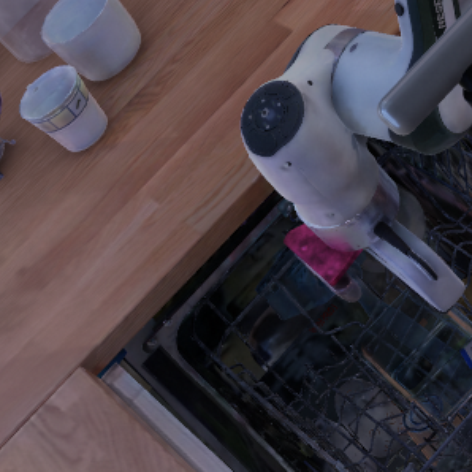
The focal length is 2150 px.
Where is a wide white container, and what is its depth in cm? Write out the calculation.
Pixel: (91, 24)
Edges: (65, 60), (121, 3)
Apparent size = sqrt((121 - 65)^2 + (60 - 3)^2) = 80 px
Physical size ≈ 9.7 cm
Distance = focal length * physical size / apparent size = 2150 * 9.7 / 80 = 260.7 cm
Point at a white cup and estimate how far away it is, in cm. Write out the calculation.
Pixel: (73, 121)
Edges: (38, 77), (85, 148)
Apparent size = sqrt((85 - 38)^2 + (148 - 77)^2) = 85 px
Physical size ≈ 10.4 cm
Distance = focal length * physical size / apparent size = 2150 * 10.4 / 85 = 263.1 cm
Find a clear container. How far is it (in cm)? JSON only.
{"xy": [5, 5], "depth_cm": 268.4}
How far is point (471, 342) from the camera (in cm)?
221.2
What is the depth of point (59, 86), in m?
2.549
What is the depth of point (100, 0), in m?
2.636
